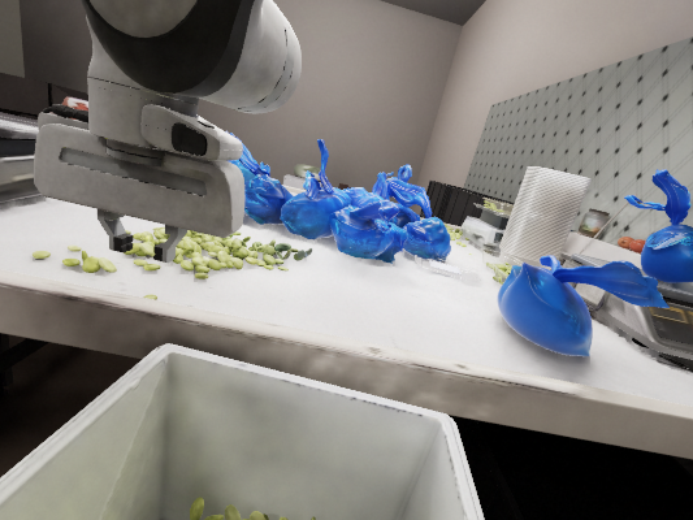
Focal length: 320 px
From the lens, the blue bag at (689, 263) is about 65 centimetres away.
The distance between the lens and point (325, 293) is 53 centimetres.
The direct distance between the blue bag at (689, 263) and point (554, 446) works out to 58 centimetres.
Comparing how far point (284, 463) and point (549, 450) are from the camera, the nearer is point (284, 463).
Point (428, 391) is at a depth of 37 centimetres.
